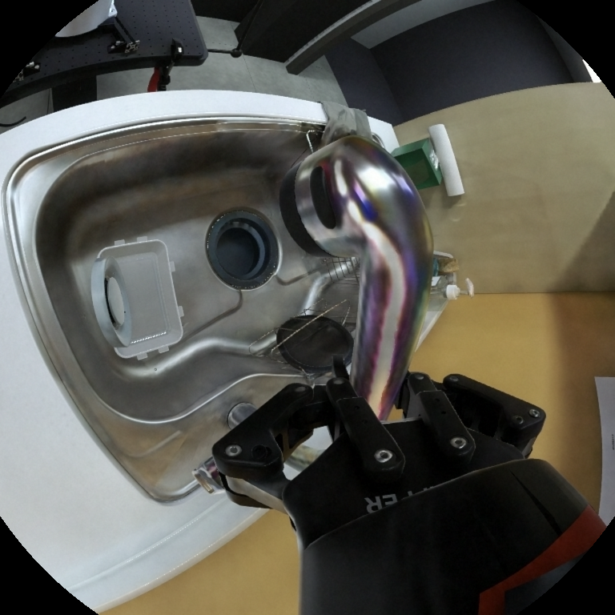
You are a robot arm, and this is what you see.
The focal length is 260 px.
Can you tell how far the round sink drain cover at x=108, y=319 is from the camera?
That's 10 inches.
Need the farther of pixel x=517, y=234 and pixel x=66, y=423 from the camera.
Pixel x=517, y=234.
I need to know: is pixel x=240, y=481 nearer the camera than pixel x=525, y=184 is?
yes
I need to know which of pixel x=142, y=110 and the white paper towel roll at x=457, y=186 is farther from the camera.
The white paper towel roll at x=457, y=186, by depth.
